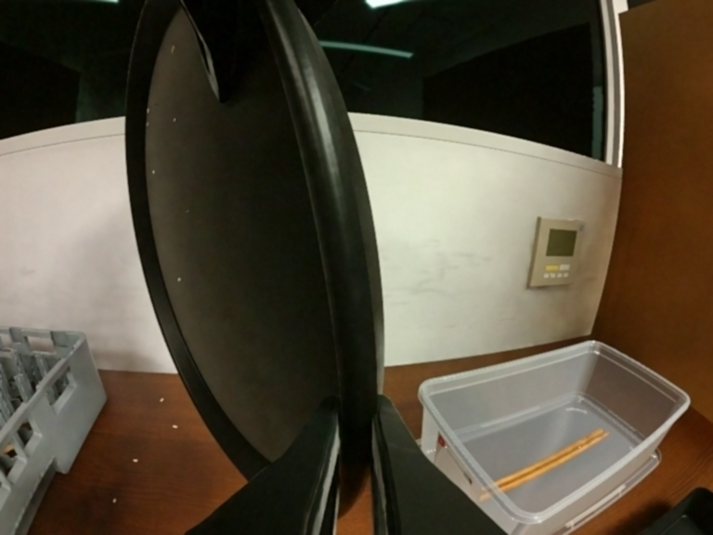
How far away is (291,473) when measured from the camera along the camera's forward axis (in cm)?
4.9

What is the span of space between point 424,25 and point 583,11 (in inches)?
17.08

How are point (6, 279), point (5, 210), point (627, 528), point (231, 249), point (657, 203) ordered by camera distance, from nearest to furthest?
point (231, 249), point (627, 528), point (5, 210), point (6, 279), point (657, 203)

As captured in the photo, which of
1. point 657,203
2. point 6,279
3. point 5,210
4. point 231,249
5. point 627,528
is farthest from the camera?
point 657,203

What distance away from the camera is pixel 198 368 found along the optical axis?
0.311m

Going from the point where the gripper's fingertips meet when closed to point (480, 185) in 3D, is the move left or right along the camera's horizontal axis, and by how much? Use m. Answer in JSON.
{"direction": "right", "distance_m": 0.190}

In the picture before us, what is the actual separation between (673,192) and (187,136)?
2.408 ft

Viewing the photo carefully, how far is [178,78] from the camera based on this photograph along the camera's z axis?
16.8 centimetres

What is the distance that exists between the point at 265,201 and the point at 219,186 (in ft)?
0.148

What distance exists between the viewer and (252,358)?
17.2 cm

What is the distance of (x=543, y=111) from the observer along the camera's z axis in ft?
1.749

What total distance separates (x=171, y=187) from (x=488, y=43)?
1.826 feet

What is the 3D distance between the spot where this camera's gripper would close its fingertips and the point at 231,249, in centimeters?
10.0

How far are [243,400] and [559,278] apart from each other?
58.1cm

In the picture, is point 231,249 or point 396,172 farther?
point 396,172

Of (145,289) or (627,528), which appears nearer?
(627,528)

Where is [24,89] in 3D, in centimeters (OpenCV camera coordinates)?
(-55.7, -29.8, 32.0)

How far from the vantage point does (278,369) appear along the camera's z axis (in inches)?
5.87

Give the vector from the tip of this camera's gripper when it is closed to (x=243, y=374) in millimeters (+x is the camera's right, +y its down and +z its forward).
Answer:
(-69, 23, 103)

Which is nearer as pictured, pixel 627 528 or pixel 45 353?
pixel 627 528

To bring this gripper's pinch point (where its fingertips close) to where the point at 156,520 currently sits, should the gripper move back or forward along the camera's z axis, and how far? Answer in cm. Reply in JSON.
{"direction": "forward", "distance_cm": 13.2}

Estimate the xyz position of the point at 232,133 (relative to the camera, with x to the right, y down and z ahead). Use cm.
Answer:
(-5.1, -5.5, 12.6)

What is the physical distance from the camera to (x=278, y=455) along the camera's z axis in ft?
0.638

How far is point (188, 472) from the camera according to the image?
0.293 m

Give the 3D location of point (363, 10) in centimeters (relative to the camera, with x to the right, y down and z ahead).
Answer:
(1.1, -39.5, 42.3)

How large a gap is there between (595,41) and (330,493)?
896mm

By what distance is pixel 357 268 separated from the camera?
0.211ft
